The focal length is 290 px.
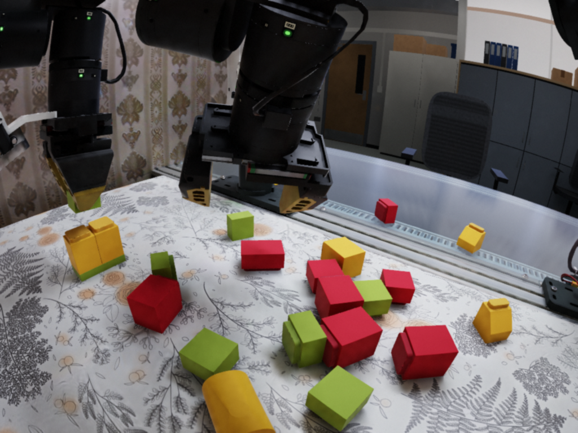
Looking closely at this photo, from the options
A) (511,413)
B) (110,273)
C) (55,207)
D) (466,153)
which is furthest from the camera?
(466,153)

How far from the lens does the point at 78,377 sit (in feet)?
0.542

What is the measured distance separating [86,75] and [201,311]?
251 millimetres

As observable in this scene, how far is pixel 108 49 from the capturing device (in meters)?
0.475

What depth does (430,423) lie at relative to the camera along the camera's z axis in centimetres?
15.7

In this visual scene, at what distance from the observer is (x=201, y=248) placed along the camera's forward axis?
1.191 feet

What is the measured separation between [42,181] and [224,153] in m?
0.521

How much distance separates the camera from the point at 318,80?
16.7 centimetres

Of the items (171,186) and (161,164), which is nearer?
(171,186)

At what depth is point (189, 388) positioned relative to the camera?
0.596 ft

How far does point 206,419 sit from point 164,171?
0.625 metres

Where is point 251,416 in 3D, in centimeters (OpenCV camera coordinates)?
(-2.1, 11.4, 13.9)

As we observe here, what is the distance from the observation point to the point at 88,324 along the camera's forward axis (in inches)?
8.60

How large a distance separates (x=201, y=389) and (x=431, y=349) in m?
0.173

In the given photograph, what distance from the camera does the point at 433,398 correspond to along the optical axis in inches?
6.98

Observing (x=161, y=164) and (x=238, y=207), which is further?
(x=161, y=164)

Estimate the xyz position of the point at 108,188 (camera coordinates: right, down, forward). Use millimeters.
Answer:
(-417, -66, 590)
